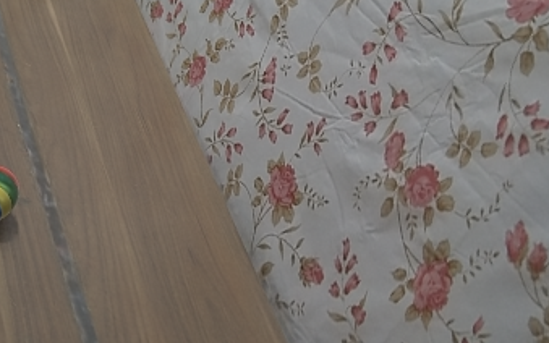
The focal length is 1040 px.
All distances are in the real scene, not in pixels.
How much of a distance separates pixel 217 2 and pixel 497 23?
0.544 m

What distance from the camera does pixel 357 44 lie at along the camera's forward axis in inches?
49.23

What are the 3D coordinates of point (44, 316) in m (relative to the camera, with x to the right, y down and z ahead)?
(-0.232, 0.146, 1.062)

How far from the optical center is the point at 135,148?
4.531 feet

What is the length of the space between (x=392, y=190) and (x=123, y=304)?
32.1cm

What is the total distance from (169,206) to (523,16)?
51.3 cm

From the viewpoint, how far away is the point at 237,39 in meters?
1.454

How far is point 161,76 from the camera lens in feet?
5.134

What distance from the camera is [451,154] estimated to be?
1.103 meters

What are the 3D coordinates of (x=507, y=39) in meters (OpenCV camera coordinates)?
(0.241, -0.136, 1.063)

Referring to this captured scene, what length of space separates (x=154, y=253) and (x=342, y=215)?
8.88 inches

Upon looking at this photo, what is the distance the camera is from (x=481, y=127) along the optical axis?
107.5 cm

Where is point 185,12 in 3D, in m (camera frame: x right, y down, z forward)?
(-0.136, -0.243, 1.580)

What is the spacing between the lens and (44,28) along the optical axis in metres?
1.498

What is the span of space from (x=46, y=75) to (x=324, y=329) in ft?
1.702

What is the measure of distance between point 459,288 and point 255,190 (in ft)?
1.252

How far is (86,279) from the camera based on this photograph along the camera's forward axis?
3.730 feet

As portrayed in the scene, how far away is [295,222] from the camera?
1.291 meters
